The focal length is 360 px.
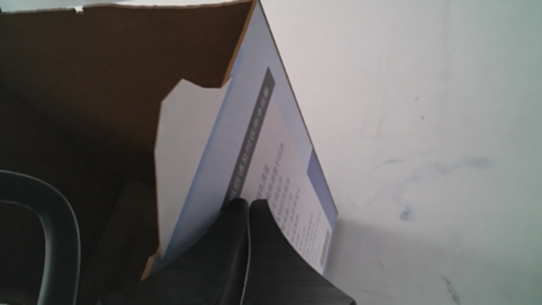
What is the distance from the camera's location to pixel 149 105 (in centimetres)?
22.1

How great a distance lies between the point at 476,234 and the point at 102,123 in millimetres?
291

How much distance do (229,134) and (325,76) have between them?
0.291m

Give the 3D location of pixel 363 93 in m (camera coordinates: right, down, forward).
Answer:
(0.093, -0.059, 0.363)

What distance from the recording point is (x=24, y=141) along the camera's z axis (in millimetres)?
279

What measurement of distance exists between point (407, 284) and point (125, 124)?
23.7cm

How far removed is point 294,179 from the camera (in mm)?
184

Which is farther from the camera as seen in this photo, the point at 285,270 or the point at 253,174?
the point at 253,174

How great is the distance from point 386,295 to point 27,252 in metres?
0.282

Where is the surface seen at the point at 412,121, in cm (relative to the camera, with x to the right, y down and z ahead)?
(13.0, -2.8, 33.1)

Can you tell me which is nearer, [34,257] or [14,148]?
[14,148]

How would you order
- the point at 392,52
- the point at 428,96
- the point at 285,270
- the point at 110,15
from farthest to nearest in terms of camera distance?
the point at 392,52
the point at 428,96
the point at 110,15
the point at 285,270

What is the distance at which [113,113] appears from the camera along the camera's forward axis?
0.248 meters

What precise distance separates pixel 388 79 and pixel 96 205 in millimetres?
311

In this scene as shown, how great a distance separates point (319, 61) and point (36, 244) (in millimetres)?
319

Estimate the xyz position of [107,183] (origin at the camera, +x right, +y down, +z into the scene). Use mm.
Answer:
(-162, 31, 360)

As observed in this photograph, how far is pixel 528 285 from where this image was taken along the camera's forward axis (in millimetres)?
247

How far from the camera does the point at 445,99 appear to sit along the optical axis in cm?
33.2

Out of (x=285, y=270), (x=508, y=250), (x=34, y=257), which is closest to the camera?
(x=285, y=270)

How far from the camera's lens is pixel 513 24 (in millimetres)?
346

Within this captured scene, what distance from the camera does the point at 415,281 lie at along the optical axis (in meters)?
0.270

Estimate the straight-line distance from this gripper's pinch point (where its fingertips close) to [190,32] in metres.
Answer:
0.084

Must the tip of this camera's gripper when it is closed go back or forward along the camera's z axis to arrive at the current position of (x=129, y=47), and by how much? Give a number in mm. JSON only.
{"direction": "forward", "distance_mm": 49}

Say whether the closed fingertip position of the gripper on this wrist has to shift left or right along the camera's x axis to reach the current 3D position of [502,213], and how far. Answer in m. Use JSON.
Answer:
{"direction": "right", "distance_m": 0.181}

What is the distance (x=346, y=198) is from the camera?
0.317 m

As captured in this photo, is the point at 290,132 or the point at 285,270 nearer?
the point at 285,270

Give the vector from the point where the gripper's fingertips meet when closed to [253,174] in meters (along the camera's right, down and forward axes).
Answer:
(0.001, -0.016, 0.009)
